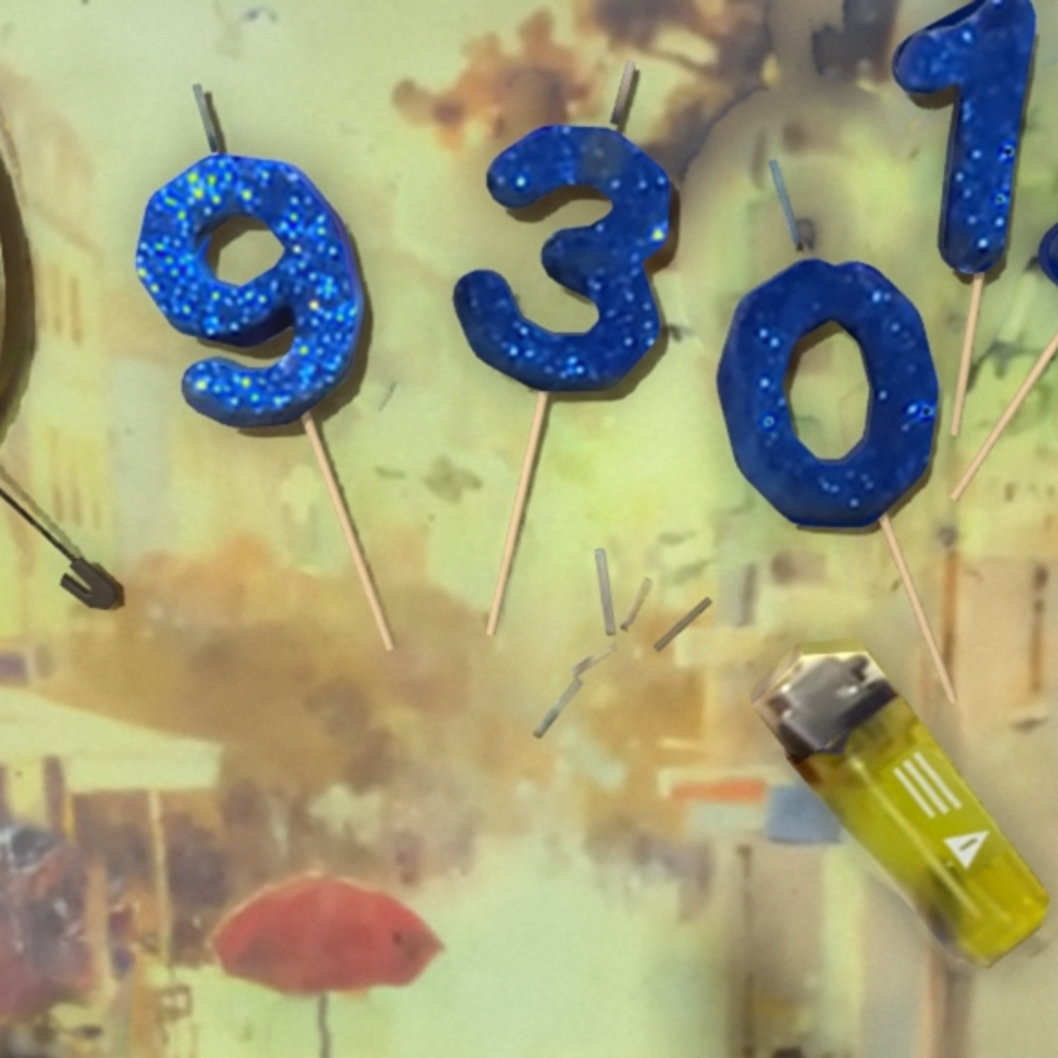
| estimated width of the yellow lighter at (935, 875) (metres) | 0.03 |
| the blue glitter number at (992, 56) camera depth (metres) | 0.31 |
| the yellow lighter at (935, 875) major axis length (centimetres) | 8 |
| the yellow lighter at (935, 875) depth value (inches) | 14 |
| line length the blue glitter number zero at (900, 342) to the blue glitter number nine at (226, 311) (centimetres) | 14 |
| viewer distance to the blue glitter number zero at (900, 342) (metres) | 0.32 |
